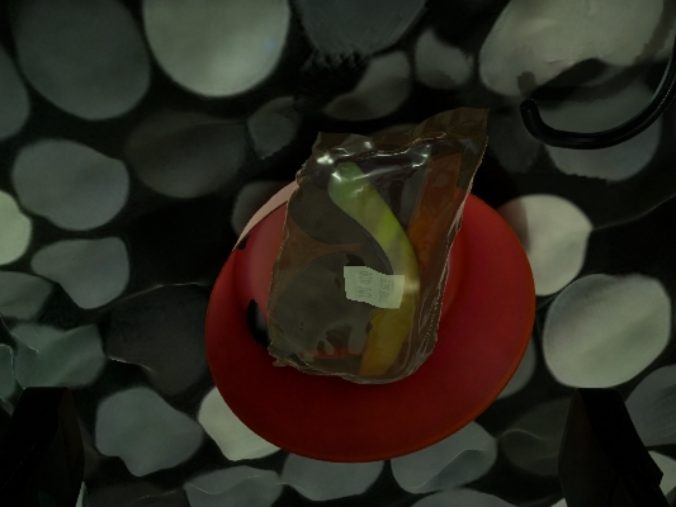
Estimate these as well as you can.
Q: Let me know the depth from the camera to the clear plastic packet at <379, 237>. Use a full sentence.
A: Measured from the camera, the clear plastic packet at <379, 237> is 252 millimeters away.
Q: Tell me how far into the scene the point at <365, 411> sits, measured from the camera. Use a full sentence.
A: The point at <365, 411> has a depth from the camera of 335 millimeters.
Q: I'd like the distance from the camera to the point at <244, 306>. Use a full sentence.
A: The point at <244, 306> is at a depth of 332 millimeters.
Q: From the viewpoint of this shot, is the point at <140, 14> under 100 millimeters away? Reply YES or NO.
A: NO.
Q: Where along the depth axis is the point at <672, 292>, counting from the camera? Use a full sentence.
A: In this image, the depth of the point at <672, 292> is roughly 328 millimeters.
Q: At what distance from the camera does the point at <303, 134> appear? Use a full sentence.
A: The distance between the lens and the point at <303, 134> is 282 millimeters.
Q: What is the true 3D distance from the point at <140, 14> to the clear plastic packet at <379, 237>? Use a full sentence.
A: The distance from the point at <140, 14> to the clear plastic packet at <379, 237> is 99 millimeters.
